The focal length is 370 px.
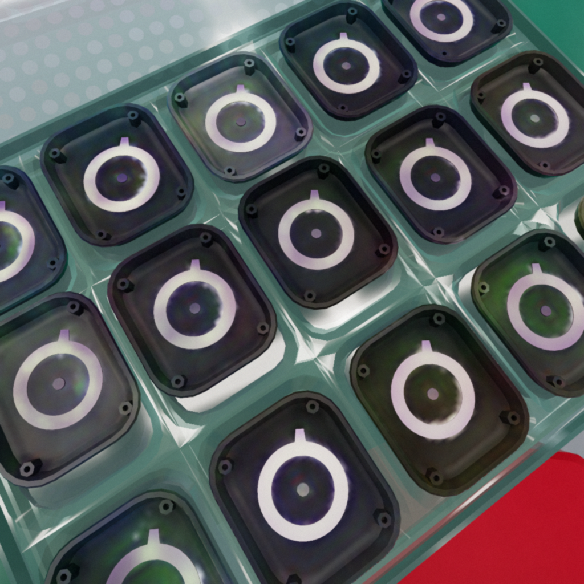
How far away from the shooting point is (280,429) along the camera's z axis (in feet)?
0.324

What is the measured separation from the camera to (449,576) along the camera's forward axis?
1.129ft

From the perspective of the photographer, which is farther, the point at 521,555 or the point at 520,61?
the point at 521,555

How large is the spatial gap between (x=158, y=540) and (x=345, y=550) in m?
0.046

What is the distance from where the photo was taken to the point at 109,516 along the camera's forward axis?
0.088 m

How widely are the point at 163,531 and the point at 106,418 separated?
0.032 metres

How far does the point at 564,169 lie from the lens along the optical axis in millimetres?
117

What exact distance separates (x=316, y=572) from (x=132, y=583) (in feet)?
0.145

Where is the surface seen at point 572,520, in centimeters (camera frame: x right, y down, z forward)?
(27.2, 22.2, 35.9)

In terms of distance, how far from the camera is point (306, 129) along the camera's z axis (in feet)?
0.390

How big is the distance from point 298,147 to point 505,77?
0.080 metres

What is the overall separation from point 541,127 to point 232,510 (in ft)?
0.498

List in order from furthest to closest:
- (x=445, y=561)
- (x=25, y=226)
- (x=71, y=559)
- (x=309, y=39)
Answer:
(x=445, y=561) > (x=309, y=39) > (x=25, y=226) > (x=71, y=559)

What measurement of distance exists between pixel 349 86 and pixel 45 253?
111 millimetres

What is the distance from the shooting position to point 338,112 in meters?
0.119

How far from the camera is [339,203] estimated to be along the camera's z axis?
0.382 feet

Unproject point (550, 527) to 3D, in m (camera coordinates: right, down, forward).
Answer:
(0.249, 0.226, 0.357)

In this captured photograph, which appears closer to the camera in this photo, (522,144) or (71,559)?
(71,559)

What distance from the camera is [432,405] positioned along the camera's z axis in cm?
10.2

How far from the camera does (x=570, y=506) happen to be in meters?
0.362

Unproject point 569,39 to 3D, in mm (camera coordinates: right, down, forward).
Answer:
(116, -106, 155)

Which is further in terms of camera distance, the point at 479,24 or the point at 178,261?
the point at 479,24

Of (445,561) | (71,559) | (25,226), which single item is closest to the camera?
(71,559)
